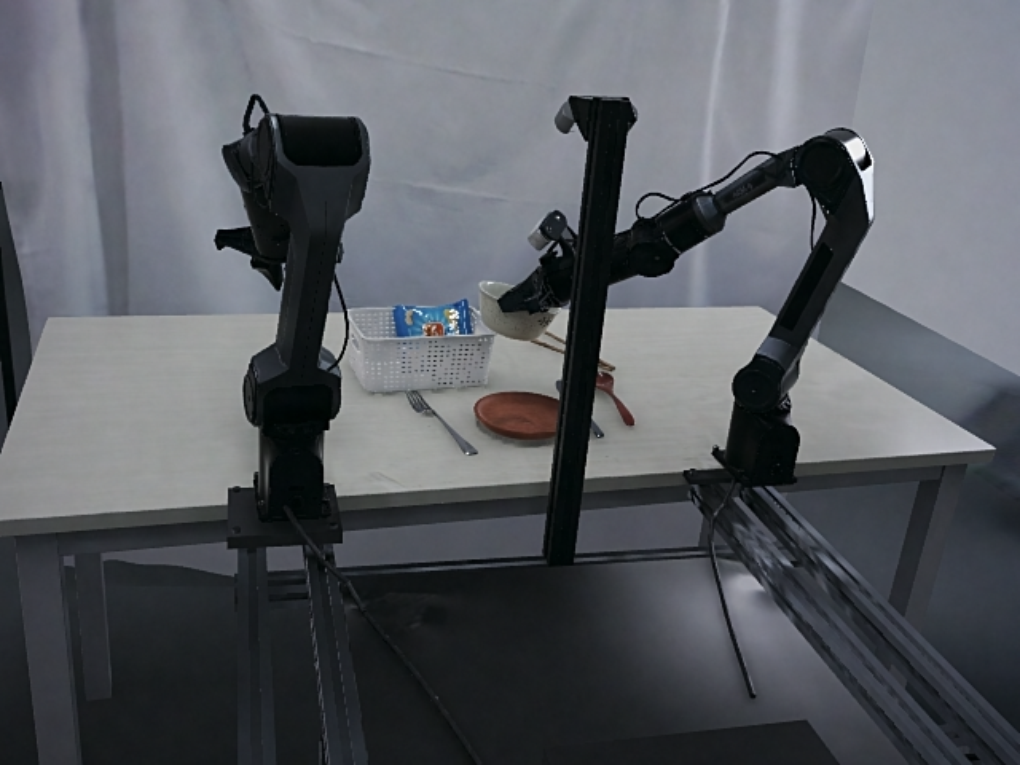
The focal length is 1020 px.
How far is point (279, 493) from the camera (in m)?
1.10
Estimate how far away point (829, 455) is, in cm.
147.3
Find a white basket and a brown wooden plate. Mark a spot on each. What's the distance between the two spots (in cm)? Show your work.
White basket: pixel (388, 364), depth: about 152.5 cm
Brown wooden plate: pixel (541, 423), depth: about 146.1 cm
Offset in the image plane: about 24.3 cm
Depth offset = 152.5 - 146.1 = 6.4 cm
Distance = sqrt(offset in the image plane^2 + depth offset^2) = sqrt(24.3^2 + 6.4^2) = 25.1 cm
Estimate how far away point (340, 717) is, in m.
0.88
